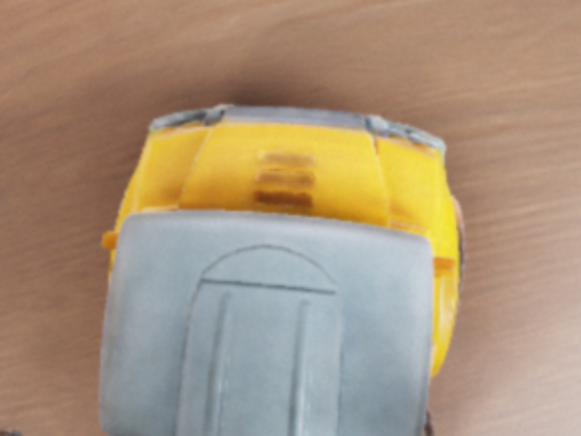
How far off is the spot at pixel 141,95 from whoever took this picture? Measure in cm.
The spot at pixel 141,95 sits about 13.4 cm away.
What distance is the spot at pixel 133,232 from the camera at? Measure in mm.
The spot at pixel 133,232 sits about 68 mm away.
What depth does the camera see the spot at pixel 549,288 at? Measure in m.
Estimated at 0.129 m.
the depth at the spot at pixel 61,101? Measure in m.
0.135 m, roughly.
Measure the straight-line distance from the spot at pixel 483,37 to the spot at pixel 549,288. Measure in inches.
It's about 2.4 in.
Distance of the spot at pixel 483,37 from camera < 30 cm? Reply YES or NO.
YES
